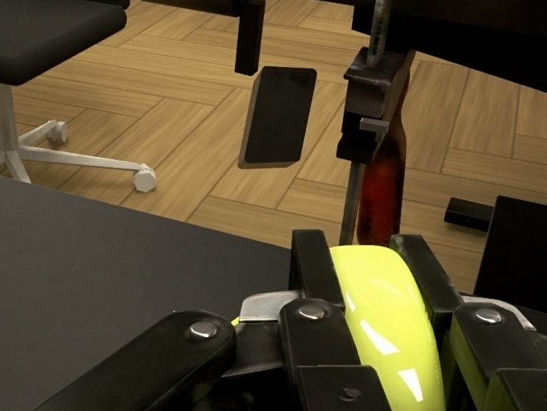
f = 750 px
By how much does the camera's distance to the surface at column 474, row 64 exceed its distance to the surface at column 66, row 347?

0.12 meters.

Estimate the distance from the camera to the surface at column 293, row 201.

1.94 meters.

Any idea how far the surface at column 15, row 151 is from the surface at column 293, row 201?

0.70 meters.

